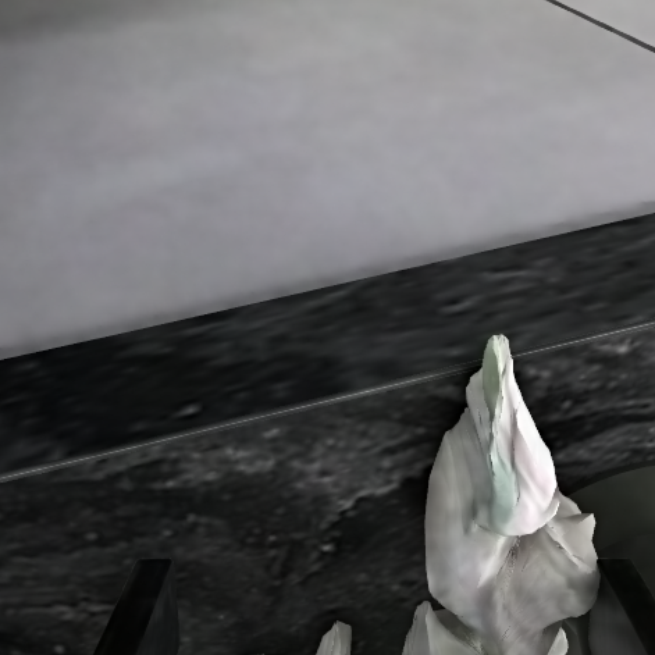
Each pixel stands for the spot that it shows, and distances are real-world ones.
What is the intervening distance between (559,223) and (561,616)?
4.88 inches

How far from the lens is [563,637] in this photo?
0.592 ft

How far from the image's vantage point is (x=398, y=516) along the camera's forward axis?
0.620 feet

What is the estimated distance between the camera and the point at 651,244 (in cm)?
19.2

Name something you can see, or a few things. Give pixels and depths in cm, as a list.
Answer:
- crumpled tissue (492, 569): 15.3 cm

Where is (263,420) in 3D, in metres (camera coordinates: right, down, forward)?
(-0.014, 0.020, 0.164)

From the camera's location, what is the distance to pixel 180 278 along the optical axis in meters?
0.237

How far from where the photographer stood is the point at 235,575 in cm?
19.1

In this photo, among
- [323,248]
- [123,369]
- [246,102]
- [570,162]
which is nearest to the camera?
[123,369]

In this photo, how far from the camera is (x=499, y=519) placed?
0.478 feet

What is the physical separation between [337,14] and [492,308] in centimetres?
37.4

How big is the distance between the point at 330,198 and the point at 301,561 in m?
0.131

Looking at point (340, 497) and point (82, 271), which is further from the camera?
point (82, 271)

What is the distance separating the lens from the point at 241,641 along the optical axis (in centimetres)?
20.7

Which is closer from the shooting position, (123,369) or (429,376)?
(429,376)

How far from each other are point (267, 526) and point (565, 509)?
0.071 metres

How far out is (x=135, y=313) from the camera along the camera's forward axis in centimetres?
22.4

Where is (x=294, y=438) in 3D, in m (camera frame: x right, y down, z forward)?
(-0.007, 0.025, 0.168)
